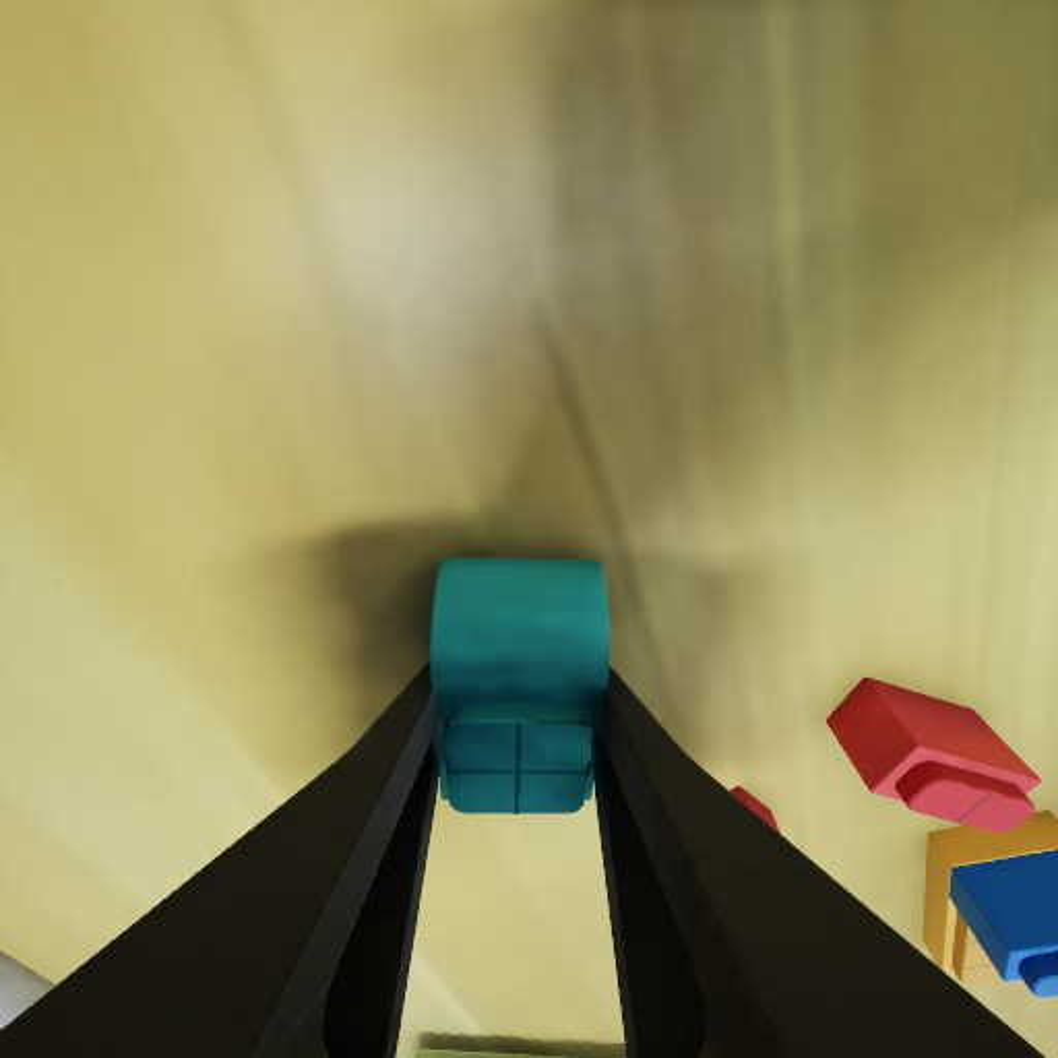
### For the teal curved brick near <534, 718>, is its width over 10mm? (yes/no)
yes

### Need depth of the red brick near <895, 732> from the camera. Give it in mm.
109mm

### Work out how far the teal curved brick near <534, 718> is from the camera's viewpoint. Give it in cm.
9.2cm

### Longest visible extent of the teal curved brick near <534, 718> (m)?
0.050m

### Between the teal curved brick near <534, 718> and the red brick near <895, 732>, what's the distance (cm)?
7.7cm

